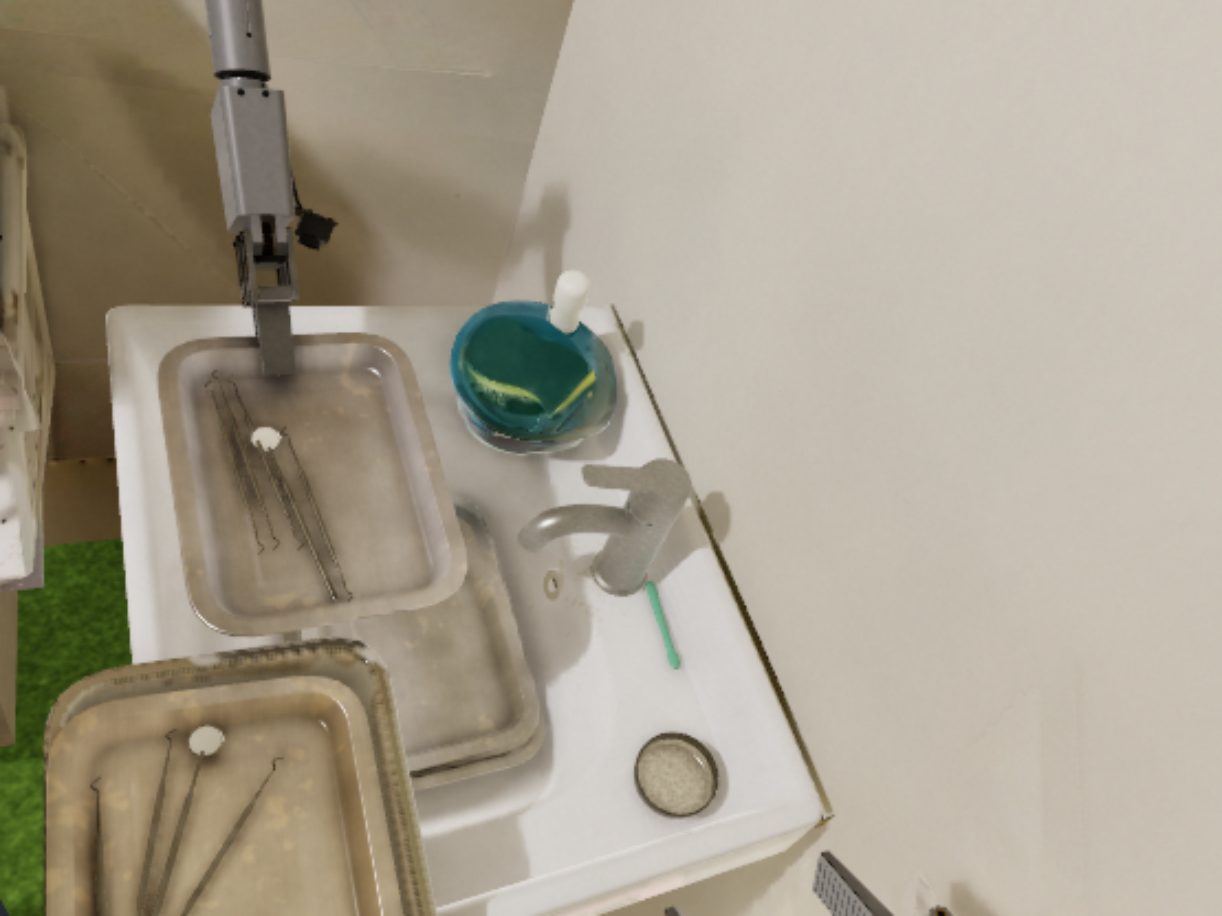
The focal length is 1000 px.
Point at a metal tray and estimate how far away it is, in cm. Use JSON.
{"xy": [337, 410], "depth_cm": 80.6}
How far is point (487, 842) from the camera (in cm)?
77.0
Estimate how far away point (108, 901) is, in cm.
58.9
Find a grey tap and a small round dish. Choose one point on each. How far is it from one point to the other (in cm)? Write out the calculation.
Grey tap: at (628, 522), depth ~ 89.1 cm
Small round dish: at (661, 776), depth ~ 85.8 cm
Difference across the image ~ 21.8 cm
Depth difference = 89.1 - 85.8 = 3.3 cm
Straight-line distance = sqrt(difference across the image**2 + depth difference**2) = sqrt(21.8**2 + 3.3**2) = 22.0 cm
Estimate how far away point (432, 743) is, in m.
0.891
